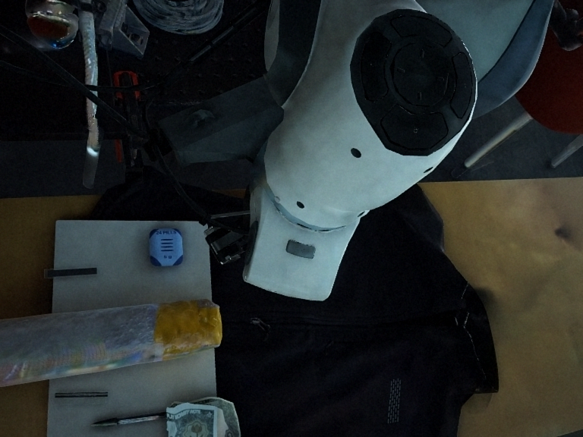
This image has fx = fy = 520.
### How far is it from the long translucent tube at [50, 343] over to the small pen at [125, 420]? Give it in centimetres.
Around 13.2 cm.

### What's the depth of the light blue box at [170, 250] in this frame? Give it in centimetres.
Around 69.3 cm.

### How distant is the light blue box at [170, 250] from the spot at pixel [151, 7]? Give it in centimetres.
Around 32.6 cm.

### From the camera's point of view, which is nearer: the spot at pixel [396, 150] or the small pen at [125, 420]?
The spot at pixel [396, 150].

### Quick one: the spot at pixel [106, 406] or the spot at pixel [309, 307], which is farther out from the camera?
The spot at pixel [309, 307].

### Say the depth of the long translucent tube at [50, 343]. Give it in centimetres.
Around 57.9 cm.

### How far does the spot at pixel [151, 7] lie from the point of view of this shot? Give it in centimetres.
Around 69.6 cm.

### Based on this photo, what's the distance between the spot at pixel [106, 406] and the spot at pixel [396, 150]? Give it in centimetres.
Around 53.5 cm.

